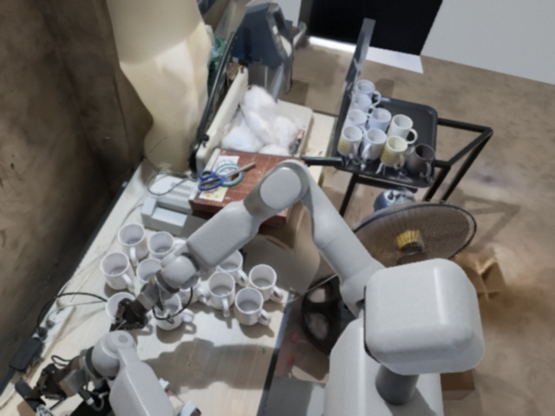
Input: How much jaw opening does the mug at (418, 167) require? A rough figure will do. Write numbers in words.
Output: nine centimetres
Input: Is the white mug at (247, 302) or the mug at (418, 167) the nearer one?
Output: the white mug
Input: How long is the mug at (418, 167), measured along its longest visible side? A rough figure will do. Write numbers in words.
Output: twelve centimetres
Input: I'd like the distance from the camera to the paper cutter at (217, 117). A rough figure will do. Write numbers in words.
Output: one hundred sixty-two centimetres
